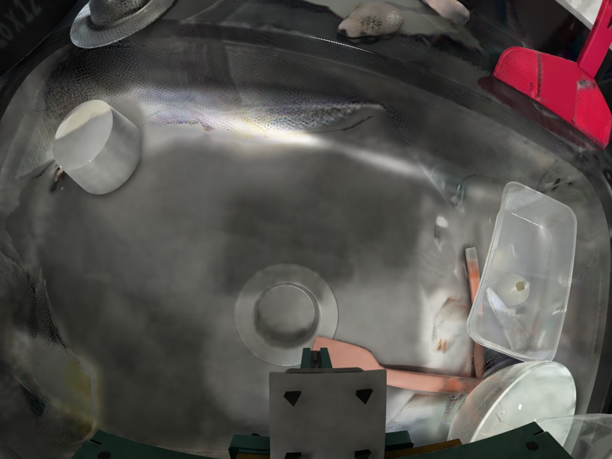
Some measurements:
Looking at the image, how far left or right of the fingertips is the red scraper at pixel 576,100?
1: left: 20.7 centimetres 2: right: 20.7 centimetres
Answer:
2
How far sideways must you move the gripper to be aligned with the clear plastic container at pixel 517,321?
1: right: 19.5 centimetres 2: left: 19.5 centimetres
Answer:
1
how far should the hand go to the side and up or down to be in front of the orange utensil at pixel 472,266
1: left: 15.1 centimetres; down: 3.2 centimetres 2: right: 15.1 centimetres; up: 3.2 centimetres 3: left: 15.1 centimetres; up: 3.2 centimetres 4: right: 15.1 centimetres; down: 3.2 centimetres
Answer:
2
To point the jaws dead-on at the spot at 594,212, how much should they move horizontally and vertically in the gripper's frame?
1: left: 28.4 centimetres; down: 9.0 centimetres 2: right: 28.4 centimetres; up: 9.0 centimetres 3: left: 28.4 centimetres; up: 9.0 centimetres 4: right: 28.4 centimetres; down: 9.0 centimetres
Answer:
2
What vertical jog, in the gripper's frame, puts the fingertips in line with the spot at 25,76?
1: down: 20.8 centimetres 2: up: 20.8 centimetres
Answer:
2
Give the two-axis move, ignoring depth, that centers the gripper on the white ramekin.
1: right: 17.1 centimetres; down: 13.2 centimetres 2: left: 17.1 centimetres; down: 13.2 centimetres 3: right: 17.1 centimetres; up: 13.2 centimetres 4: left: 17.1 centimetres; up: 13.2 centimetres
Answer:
4
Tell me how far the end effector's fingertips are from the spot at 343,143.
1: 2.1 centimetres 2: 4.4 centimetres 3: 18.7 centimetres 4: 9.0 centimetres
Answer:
3
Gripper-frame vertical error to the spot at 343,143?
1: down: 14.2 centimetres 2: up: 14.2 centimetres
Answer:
2
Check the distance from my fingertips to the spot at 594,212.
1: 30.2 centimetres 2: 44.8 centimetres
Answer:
1
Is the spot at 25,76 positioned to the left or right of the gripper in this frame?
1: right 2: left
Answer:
2
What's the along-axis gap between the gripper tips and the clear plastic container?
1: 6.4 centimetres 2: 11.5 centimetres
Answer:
1
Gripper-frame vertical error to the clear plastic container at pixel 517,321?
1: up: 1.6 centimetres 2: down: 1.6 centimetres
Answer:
2
